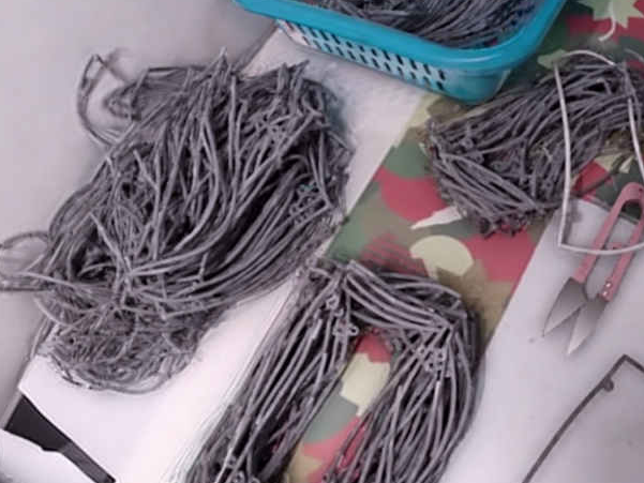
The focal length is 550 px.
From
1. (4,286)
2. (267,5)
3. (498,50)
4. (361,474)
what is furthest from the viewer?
(267,5)

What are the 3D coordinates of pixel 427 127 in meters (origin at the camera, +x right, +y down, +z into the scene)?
(0.061, -0.067, 0.317)

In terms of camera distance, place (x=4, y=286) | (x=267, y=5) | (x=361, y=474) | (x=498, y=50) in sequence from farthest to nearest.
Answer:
(x=267, y=5) > (x=4, y=286) > (x=498, y=50) > (x=361, y=474)

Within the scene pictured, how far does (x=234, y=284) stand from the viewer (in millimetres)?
290

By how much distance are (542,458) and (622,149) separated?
18.2 centimetres

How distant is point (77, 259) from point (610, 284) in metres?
0.28

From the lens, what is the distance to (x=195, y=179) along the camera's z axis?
0.29 metres

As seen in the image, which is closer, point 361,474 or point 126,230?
point 361,474

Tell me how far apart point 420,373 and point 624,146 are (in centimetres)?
17.8

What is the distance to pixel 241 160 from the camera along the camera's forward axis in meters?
0.30

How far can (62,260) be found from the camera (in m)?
0.28

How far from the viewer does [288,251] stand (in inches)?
12.04

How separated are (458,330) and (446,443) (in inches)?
2.09

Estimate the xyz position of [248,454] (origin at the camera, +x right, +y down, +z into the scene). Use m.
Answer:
(-0.035, 0.099, 0.243)

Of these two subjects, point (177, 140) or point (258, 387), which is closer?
point (258, 387)

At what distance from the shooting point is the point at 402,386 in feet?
0.81

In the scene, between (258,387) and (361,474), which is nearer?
(361,474)

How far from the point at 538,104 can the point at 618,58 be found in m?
0.08

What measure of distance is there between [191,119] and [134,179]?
0.164ft

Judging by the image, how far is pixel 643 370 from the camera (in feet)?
0.76

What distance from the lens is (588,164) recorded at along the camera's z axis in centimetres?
28.9

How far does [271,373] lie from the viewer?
273 mm

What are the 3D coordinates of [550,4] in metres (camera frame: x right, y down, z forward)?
(0.120, -0.129, 0.260)
